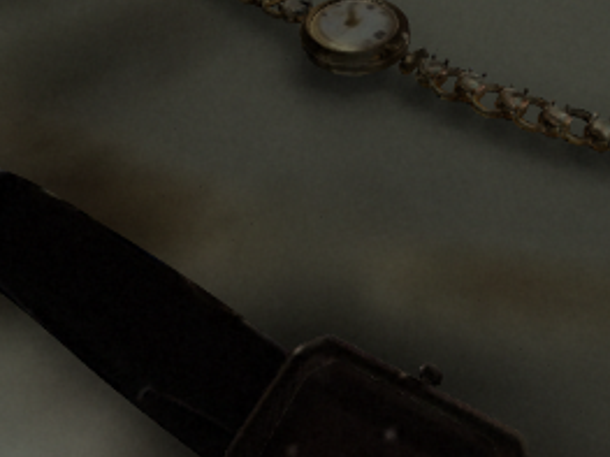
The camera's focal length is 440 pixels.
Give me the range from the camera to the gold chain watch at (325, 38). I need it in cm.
8.7 centimeters
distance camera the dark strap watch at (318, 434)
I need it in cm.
5.0 centimeters
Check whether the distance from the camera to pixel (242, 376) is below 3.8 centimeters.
no
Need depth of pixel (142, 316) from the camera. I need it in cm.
6.6 centimeters
